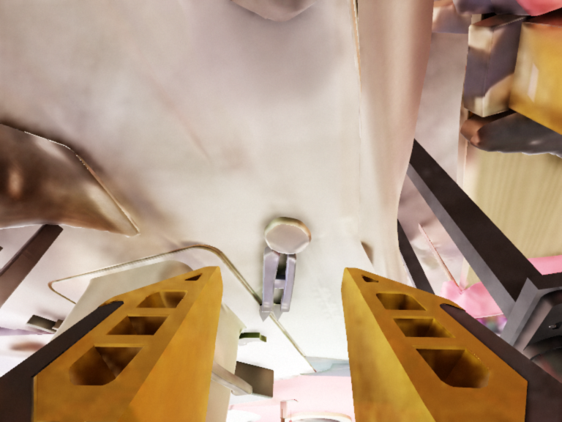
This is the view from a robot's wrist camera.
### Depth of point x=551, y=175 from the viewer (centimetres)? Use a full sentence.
The estimated depth of point x=551, y=175 from the camera is 52.0 cm.

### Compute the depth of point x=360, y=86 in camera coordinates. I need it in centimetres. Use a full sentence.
The z-distance from the camera to point x=360, y=86 is 10.3 cm.

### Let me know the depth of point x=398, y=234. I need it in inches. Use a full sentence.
Point x=398, y=234 appears at a camera distance of 36.8 in.

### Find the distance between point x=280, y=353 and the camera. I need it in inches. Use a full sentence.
The range from the camera to point x=280, y=353 is 12.0 in.

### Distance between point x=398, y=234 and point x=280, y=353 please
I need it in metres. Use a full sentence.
The distance from point x=398, y=234 to point x=280, y=353 is 0.780 m.

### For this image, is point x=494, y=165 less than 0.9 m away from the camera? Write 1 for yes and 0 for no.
1

